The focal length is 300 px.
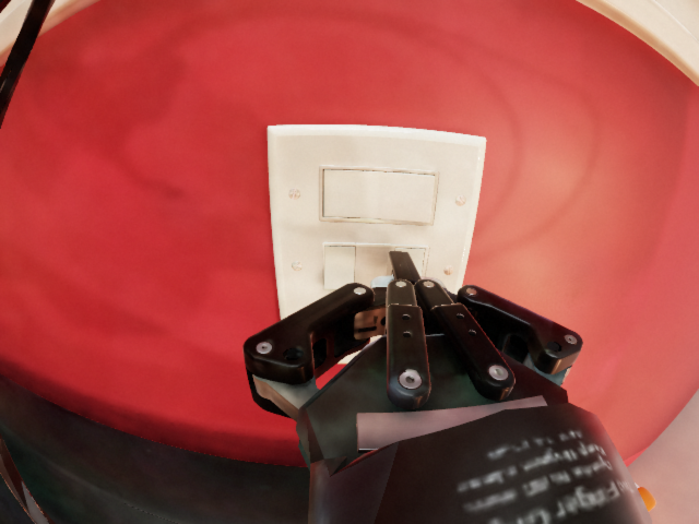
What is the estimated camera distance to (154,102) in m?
0.140

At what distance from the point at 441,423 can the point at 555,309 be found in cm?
21.1

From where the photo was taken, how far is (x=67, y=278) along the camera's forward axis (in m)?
0.196

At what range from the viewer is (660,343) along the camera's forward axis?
251 millimetres

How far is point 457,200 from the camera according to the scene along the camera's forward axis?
0.164 metres

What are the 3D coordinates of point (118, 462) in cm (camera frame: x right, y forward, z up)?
(-25.2, 20.8, -21.8)

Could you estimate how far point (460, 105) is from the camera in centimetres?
14.7

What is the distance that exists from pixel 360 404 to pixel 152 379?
11.18 inches

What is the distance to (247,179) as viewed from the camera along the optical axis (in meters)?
0.166

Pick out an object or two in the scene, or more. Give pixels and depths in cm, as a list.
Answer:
- light switch (395, 202): 16.3 cm
- switch plate (351, 149): 15.3 cm

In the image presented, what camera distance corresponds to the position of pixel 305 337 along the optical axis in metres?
0.093

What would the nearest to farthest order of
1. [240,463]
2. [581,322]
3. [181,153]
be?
[181,153], [581,322], [240,463]

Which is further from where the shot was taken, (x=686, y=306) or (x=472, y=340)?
(x=686, y=306)

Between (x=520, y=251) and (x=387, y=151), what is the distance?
0.385 feet

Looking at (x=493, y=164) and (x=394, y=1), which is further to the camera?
(x=493, y=164)

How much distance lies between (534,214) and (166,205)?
0.245 meters

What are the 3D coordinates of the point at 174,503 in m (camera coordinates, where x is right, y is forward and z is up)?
(-0.167, 0.187, -0.231)

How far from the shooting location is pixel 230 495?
210 millimetres
